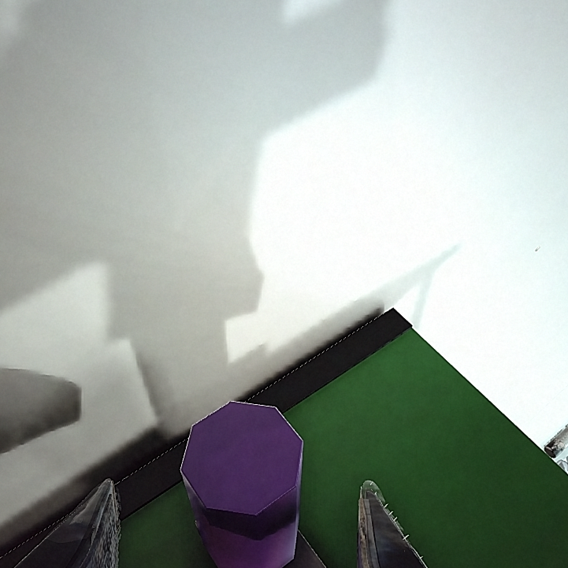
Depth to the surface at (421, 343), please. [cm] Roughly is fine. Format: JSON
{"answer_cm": 17}
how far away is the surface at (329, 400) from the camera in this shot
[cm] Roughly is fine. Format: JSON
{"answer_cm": 16}
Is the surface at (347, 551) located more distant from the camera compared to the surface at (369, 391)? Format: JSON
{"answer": false}
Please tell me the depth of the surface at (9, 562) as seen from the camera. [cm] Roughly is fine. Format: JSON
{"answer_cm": 13}
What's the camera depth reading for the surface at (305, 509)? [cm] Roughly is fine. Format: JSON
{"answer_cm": 14}
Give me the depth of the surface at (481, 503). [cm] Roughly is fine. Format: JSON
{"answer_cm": 14}
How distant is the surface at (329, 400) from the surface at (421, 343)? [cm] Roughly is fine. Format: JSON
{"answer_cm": 3}
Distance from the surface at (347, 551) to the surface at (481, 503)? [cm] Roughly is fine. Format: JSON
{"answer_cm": 3}
